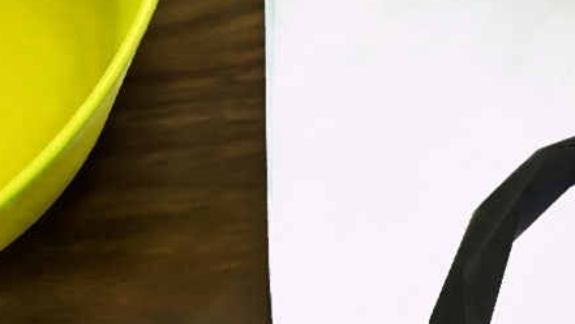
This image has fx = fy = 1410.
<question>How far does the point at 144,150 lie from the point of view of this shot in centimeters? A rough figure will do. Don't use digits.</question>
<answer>thirty-three centimetres</answer>
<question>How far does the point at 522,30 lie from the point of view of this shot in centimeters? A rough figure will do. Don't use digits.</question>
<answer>thirty-three centimetres</answer>
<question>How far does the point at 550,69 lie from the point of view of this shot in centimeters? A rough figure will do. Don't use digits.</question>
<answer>thirty-two centimetres</answer>
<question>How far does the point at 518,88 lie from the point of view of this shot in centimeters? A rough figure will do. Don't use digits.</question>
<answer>thirty-two centimetres</answer>
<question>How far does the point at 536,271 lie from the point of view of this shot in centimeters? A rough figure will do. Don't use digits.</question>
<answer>thirty centimetres</answer>
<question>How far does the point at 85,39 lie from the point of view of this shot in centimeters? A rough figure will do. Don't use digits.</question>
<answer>thirty-four centimetres</answer>
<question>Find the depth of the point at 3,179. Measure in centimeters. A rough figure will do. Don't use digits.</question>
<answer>thirty-three centimetres</answer>
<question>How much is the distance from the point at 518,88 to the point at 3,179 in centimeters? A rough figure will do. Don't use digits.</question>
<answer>twelve centimetres</answer>
